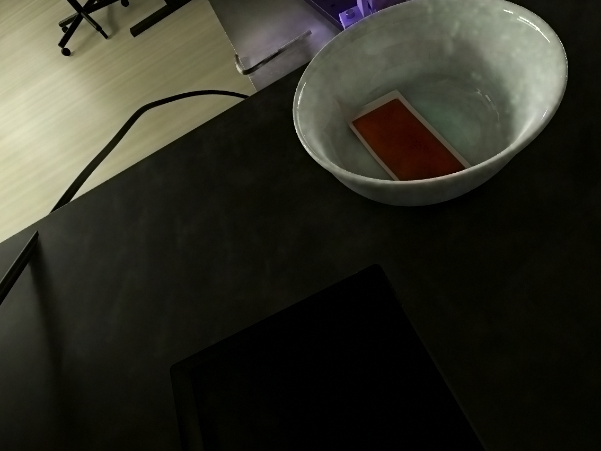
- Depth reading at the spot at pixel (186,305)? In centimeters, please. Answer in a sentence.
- That's 20.7cm.
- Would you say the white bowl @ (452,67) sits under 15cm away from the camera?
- no
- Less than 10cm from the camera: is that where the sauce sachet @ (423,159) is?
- no
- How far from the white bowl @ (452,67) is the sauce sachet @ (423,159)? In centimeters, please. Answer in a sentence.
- It's about 6.3cm.
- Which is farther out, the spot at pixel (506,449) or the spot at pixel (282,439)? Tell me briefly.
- The spot at pixel (282,439), I'd say.
